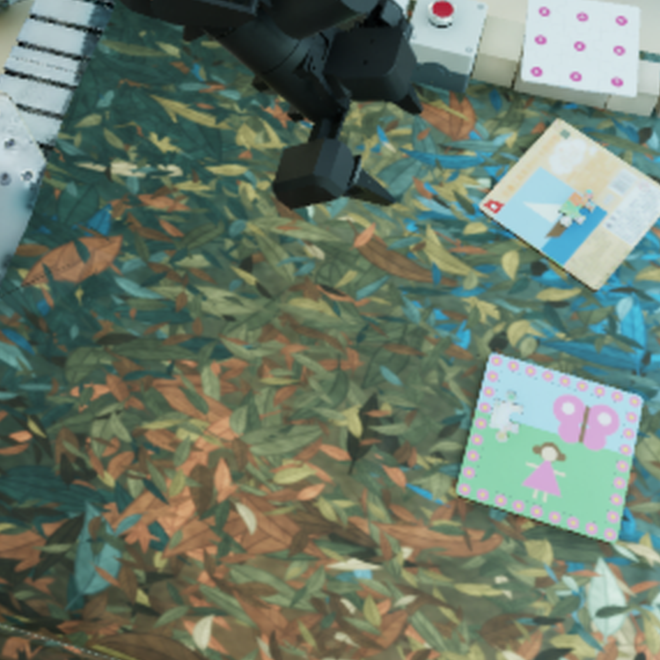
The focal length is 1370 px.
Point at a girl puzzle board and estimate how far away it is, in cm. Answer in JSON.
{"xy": [529, 429], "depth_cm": 128.1}
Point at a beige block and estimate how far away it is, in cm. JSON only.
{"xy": [496, 42], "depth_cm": 146.0}
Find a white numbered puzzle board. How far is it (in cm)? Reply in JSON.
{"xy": [568, 33], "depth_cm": 146.3}
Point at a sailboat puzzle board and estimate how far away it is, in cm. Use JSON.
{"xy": [536, 186], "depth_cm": 141.8}
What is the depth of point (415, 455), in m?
1.27
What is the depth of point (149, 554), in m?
1.23
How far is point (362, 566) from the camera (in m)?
1.22
